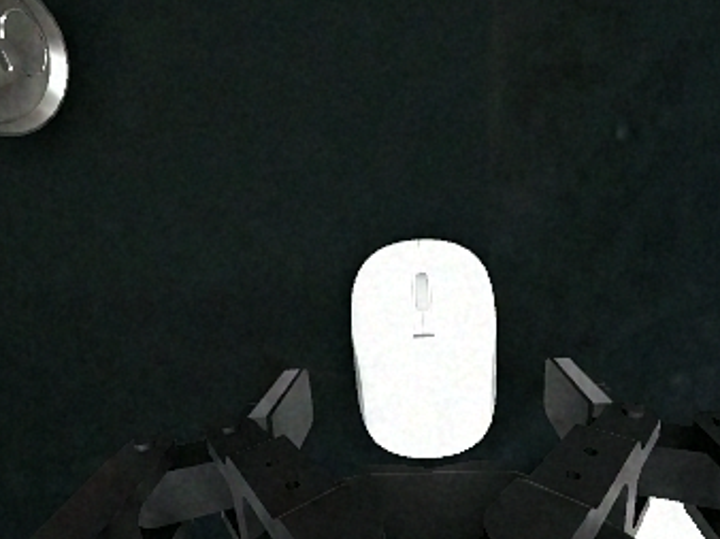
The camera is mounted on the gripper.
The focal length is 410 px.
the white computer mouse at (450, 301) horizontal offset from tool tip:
right by 0.9 cm
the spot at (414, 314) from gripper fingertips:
2.6 cm
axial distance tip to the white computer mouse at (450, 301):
1.1 cm
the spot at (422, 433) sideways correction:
left by 0.1 cm
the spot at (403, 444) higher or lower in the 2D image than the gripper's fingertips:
lower
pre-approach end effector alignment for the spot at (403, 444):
left by 0.9 cm / down by 3.4 cm
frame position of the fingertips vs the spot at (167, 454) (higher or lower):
higher
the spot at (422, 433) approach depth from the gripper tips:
0.7 cm
